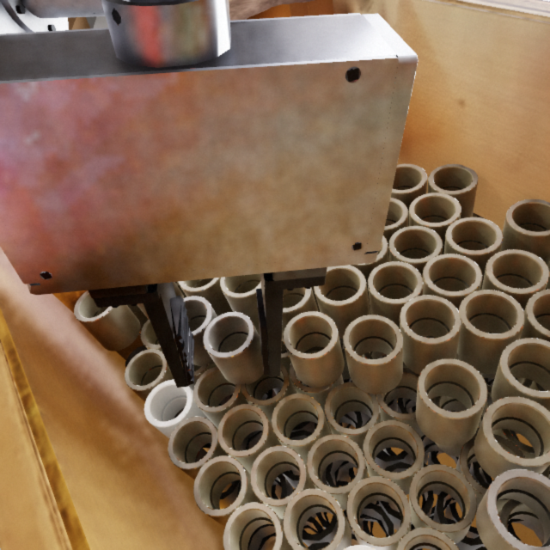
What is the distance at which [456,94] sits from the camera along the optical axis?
278mm

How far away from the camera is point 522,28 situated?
8.76 inches

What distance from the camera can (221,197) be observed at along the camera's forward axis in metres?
0.154

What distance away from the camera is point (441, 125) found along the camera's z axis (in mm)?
303

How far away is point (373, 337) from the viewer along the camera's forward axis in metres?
0.263

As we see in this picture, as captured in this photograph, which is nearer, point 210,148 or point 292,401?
point 210,148

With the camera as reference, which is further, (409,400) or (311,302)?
(409,400)

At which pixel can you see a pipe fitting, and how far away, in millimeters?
[220, 341], 284 millimeters

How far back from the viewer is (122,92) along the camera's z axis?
125mm

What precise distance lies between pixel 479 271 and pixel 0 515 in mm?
242

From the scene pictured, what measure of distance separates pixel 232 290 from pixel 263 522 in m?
0.143

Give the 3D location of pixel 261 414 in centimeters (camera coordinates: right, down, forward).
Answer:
(-0.8, 8.4, 26.6)

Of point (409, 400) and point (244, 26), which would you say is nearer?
point (244, 26)

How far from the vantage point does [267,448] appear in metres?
0.262

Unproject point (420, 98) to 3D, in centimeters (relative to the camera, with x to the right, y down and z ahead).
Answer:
(10.0, -12.1, 30.3)

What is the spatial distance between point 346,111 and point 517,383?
15.7 cm

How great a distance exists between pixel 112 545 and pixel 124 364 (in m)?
0.247

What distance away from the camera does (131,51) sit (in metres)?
0.124
